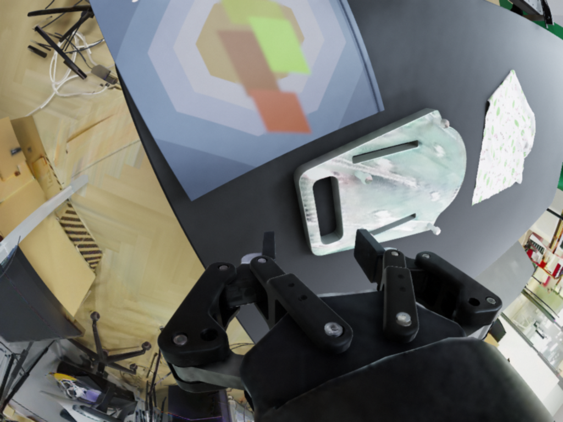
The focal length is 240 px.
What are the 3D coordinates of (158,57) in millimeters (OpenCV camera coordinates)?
(-97, -121, 149)

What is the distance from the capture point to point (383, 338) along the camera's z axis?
70mm

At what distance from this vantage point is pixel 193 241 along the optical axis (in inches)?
10.84

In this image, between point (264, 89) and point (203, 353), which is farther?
point (264, 89)

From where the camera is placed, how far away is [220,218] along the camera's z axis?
271 millimetres

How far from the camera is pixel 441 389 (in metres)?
0.027

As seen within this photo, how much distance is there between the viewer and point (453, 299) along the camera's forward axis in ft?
0.336

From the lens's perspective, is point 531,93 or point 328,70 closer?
point 328,70

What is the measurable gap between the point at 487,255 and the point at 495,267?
52.5cm

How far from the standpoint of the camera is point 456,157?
0.965ft

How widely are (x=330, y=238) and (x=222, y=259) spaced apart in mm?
138

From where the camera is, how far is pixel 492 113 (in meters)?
0.303

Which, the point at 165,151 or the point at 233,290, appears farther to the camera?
the point at 165,151

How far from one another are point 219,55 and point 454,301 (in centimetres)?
22.9

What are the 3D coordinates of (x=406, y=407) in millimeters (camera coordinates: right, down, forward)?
(20, 31, 26)

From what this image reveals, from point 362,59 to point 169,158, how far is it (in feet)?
0.638

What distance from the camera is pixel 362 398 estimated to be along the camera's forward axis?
0.031m

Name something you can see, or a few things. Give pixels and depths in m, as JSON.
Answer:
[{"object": "white cloth", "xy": [500, 143], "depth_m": 0.335}, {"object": "flat board", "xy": [362, 192], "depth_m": 0.277}]
